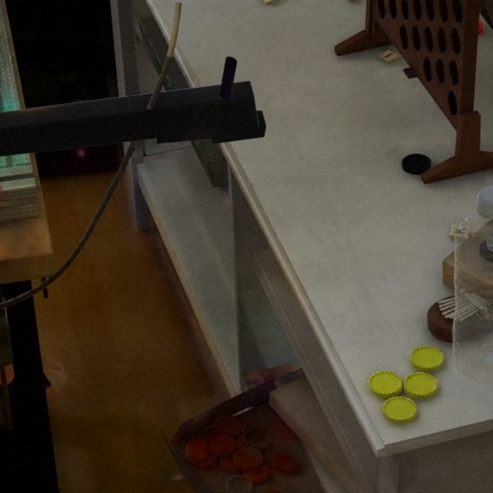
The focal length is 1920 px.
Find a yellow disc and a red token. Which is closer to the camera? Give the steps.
Yellow disc: pixel (384, 382), depth: about 179.1 cm
Red token: pixel (249, 454), depth: about 230.4 cm
Compare the depths: 179.1 < 230.4
Closer: yellow disc
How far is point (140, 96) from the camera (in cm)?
130.9
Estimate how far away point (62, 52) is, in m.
3.181
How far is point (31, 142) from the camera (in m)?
1.292
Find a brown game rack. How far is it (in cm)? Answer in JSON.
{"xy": [444, 62], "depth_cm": 200.8}
